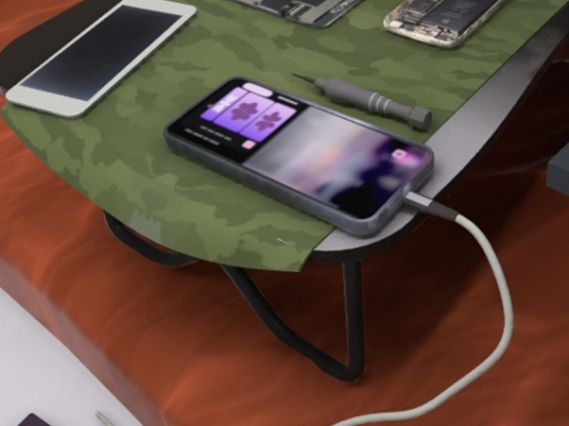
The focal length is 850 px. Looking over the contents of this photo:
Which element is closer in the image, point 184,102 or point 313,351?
point 184,102

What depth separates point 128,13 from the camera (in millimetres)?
708

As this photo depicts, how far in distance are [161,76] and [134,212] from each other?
13.2cm

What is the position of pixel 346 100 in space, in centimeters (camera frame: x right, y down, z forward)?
(4.2, -7.7, 57.7)

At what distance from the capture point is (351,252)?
0.490 metres

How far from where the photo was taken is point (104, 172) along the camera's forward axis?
0.578m

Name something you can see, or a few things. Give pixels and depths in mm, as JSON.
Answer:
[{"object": "white phone", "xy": [72, 69], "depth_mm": 655}, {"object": "white charging cable", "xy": [406, 414], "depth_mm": 511}, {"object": "charging phone", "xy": [295, 152], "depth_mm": 535}]

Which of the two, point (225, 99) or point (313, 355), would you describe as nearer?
point (225, 99)

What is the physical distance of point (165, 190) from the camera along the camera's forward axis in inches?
21.50

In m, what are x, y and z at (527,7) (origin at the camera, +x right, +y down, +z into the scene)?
(0.189, -0.160, 0.646)

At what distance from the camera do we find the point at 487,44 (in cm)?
61.6

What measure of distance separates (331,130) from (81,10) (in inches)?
11.94

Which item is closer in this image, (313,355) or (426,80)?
(426,80)

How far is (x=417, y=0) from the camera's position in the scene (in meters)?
0.662

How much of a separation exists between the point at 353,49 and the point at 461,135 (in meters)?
0.129

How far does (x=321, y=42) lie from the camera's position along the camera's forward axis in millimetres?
647

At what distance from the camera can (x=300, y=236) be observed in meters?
0.498

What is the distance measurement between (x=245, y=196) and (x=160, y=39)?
0.204 m
